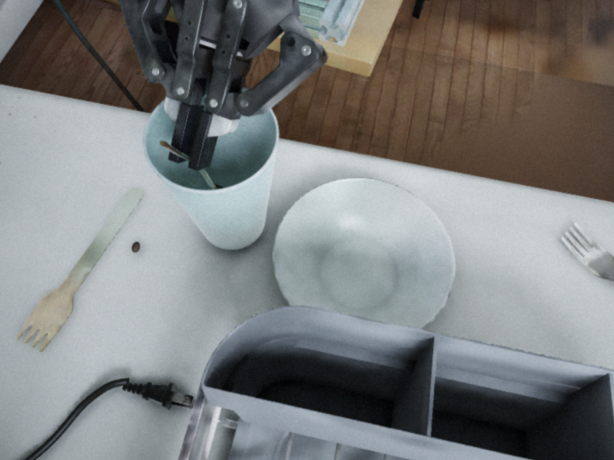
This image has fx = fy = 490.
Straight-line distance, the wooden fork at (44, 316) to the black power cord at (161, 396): 12 cm.
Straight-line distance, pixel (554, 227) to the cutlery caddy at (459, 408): 22 cm.
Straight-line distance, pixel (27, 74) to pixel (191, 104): 172 cm.
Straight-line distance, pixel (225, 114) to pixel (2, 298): 26 cm.
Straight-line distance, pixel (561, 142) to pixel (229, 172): 151 cm.
